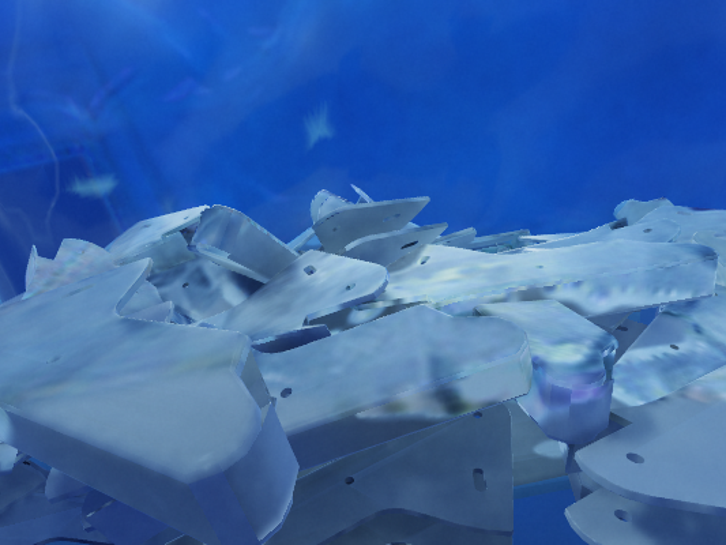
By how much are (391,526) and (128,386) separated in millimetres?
139

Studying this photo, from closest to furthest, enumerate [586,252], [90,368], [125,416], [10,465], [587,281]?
[125,416] < [90,368] < [10,465] < [587,281] < [586,252]

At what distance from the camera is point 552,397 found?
142mm

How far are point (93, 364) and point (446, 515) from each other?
130 mm

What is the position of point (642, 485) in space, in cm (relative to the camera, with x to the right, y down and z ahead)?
(6.6, 5.0, 12.3)

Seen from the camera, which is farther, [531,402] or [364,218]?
[364,218]

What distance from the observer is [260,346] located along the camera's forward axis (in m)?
0.188

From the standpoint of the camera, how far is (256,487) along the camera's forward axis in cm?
8.1

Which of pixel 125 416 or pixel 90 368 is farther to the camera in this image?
pixel 90 368

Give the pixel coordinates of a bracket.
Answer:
(582, 388)

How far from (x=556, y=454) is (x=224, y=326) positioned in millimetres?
157

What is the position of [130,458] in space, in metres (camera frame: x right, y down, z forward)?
(-0.038, 0.030, 0.085)

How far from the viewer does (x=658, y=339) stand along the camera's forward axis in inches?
9.10

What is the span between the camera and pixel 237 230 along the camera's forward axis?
213 mm

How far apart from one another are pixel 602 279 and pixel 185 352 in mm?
159

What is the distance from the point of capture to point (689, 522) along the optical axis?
0.136 m

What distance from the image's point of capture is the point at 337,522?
0.186 metres

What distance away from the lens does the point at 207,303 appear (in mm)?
260
